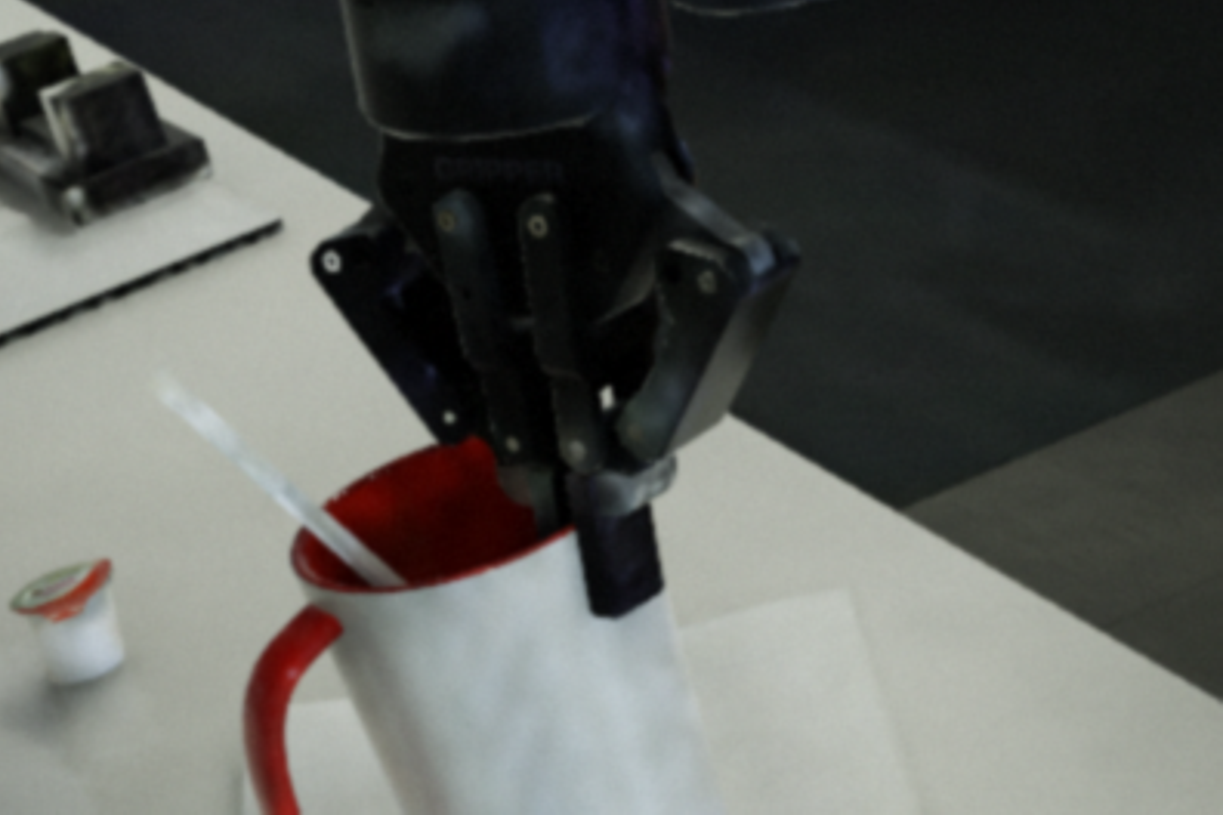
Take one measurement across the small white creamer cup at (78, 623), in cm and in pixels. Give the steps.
Actual span ~ 2.7 cm
Edges: (31, 635), (115, 614)
Span in pixels = sqrt((115 - 31)**2 + (635 - 614)**2) = 87 px
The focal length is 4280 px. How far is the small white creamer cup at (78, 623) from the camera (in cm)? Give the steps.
Distance = focal length * actual span / span in pixels = 4280 * 2.7 / 87 = 132.8 cm
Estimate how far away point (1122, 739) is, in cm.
111.3
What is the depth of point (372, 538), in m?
1.087
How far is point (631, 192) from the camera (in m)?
0.970
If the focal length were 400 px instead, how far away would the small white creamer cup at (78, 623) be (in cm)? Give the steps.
Distance = focal length * actual span / span in pixels = 400 * 2.7 / 87 = 12.4 cm
